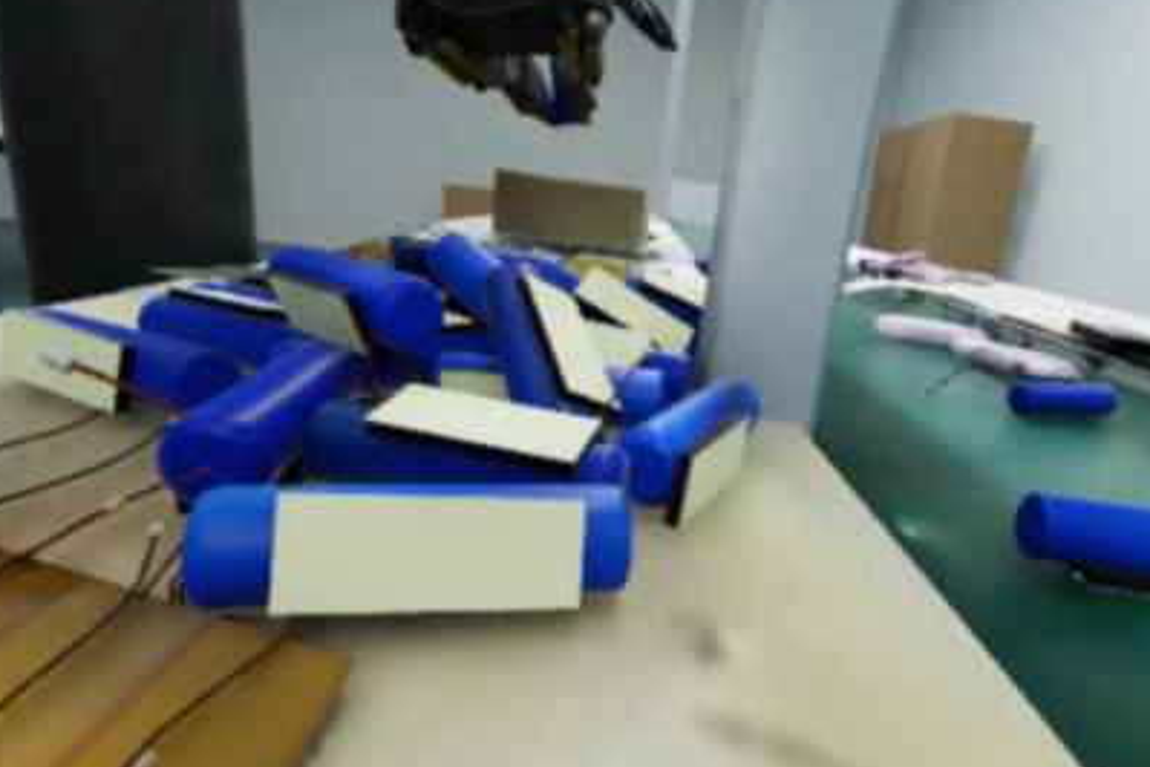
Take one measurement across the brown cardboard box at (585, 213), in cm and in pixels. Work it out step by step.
True size ~ 16.1 cm
Opposite edges: (493, 200), (648, 222)
Apparent size = sqrt((648 - 493)**2 + (222 - 200)**2) = 157 px
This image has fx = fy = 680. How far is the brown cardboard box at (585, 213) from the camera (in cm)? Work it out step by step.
Depth = focal length * true size / apparent size = 680 * 16.1 / 157 = 69.7 cm
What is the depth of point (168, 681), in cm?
8.7
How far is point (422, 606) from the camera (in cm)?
10.3
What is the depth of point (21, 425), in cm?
16.3
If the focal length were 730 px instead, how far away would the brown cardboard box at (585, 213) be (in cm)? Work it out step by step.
Depth = focal length * true size / apparent size = 730 * 16.1 / 157 = 74.9 cm
